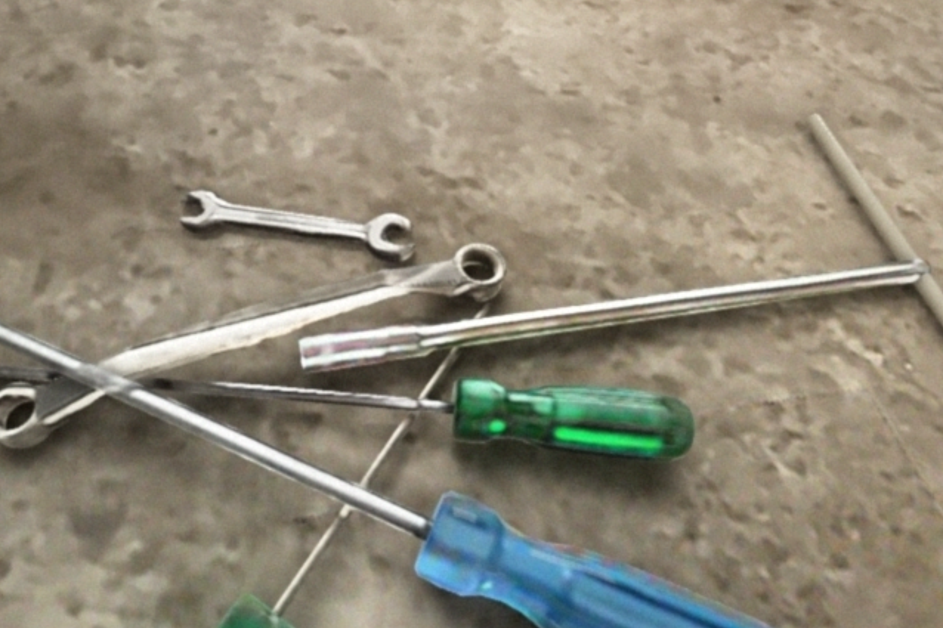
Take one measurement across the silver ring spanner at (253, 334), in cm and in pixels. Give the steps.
True span ≈ 17.1 cm
Endpoints: (115, 373), (506, 264)
Span in pixels = √((506 − 115)² + (373 − 264)²) = 406 px
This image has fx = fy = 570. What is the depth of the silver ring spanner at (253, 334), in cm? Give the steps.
Distance from the camera = focal length × true span ÷ span in pixels = 570 × 17.1 ÷ 406 = 24.0 cm
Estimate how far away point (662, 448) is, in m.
0.213
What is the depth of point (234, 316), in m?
0.225
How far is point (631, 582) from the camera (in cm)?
18.1
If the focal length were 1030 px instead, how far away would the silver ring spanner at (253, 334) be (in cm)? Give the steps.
Distance from the camera = focal length × true span ÷ span in pixels = 1030 × 17.1 ÷ 406 = 43.4 cm
